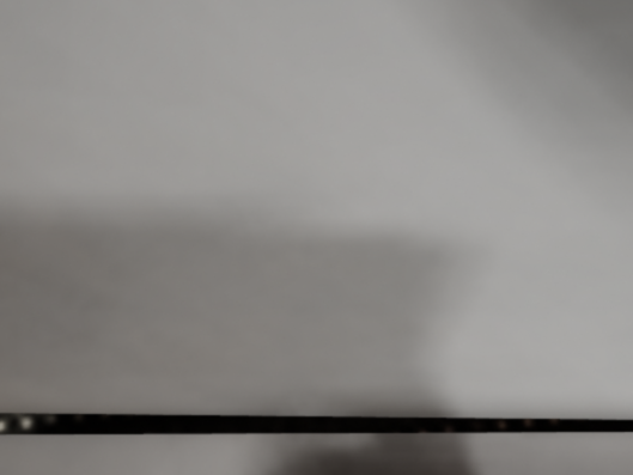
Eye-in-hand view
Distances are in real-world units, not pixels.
[INFO] point-to-point distance point [236, 192]–point [582, 357]: 0.050 m
[INFO] point-to-point distance point [555, 110]–point [61, 293]: 0.054 m
[INFO] point-to-point distance point [353, 387]–point [137, 370]: 0.026 m
[INFO] farthest of point [2, 164] and point [61, 293]: point [61, 293]
[INFO] less depth (point [353, 387] vs point [555, 110]): point [555, 110]
[INFO] lens-to-point [236, 192] distance: 0.083 m
[INFO] point [137, 370] distance from lens: 0.119 m
